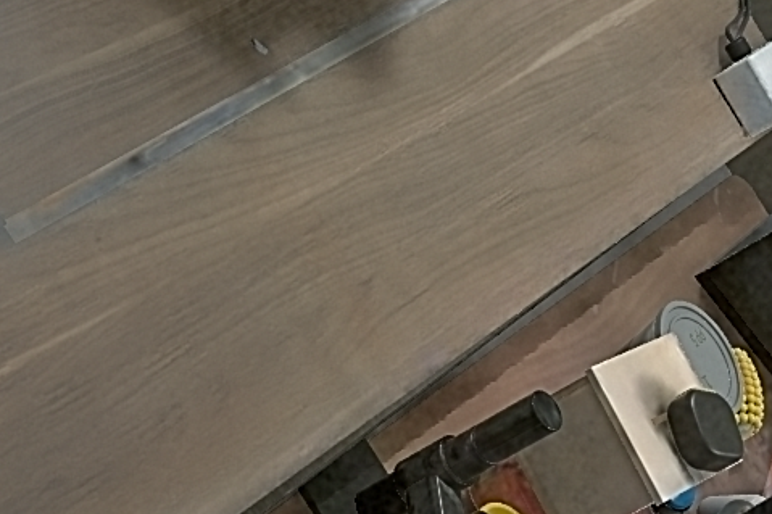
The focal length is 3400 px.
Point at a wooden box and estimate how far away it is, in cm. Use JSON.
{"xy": [585, 461], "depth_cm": 282.0}
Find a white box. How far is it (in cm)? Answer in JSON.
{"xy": [766, 94], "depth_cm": 336.0}
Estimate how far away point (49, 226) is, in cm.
245.5
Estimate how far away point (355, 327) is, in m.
2.708
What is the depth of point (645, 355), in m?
2.867
